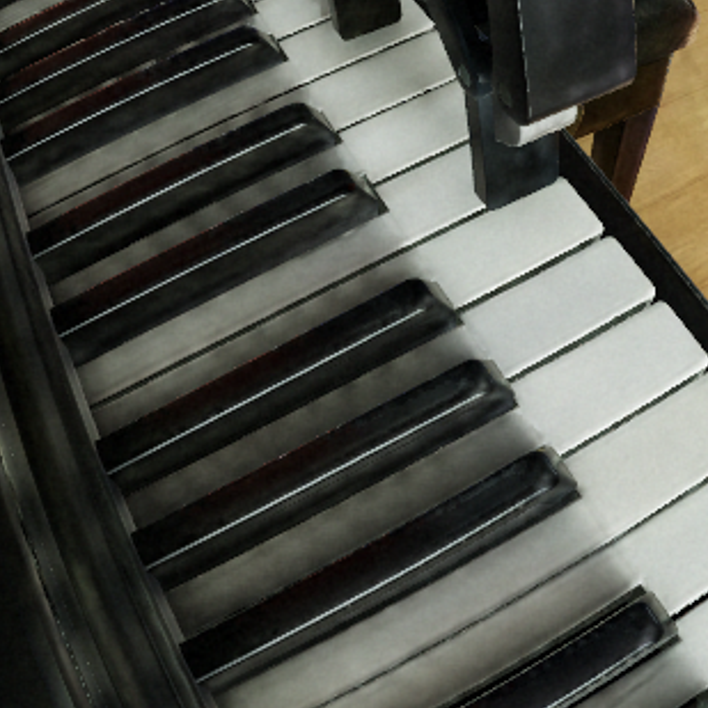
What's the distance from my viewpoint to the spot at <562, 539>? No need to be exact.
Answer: 0.20 meters
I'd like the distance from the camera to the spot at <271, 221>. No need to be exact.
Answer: 0.24 meters
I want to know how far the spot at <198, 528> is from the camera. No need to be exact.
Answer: 0.20 meters
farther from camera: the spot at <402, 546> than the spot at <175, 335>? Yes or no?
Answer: No
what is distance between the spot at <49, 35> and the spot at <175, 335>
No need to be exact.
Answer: 0.13 meters
